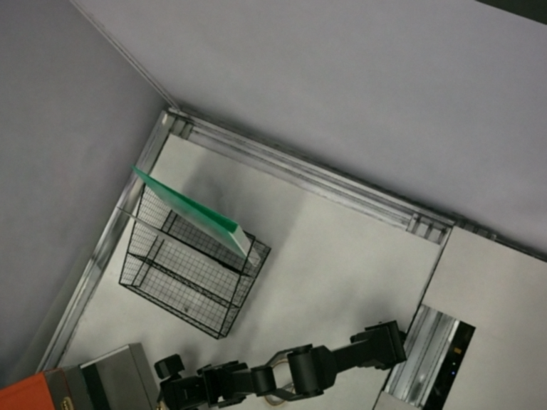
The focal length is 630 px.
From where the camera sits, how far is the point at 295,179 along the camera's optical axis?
4.861 feet

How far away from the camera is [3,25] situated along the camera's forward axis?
3.308 ft

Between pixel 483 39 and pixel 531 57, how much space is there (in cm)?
4.5

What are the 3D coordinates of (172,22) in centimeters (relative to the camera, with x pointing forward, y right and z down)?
(97.4, -15.6, -28.3)

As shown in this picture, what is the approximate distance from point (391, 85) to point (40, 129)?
0.72m

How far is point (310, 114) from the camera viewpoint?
114.9cm

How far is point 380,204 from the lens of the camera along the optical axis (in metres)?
1.44

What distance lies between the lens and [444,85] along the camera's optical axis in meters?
0.73

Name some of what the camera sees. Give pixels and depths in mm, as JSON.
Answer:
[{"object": "green folder", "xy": [178, 202], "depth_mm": 1197}, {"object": "stacked case", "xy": [76, 387], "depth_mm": 1353}, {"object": "black wire file basket", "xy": [270, 248], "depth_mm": 1398}]

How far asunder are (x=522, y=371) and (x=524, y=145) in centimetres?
70.3

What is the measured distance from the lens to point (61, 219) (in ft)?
4.64

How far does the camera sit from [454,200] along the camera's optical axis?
130.3 cm

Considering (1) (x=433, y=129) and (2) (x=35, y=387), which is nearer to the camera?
(1) (x=433, y=129)

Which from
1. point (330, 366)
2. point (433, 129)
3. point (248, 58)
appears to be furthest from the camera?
point (330, 366)

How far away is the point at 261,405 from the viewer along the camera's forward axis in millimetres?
1401

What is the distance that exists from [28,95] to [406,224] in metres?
0.83

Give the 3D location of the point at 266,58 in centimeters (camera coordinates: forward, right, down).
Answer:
(93.5, -1.1, -21.9)

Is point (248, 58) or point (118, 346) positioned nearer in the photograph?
point (248, 58)
